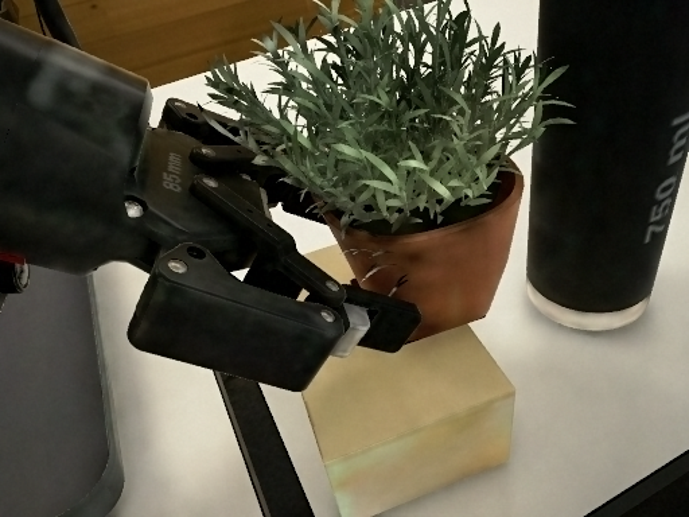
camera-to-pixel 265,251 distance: 18 centimetres
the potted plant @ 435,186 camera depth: 18 centimetres
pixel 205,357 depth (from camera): 15 centimetres
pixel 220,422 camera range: 29 centimetres
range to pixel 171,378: 32 centimetres
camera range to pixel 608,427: 26 centimetres
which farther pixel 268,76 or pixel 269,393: Pixel 268,76
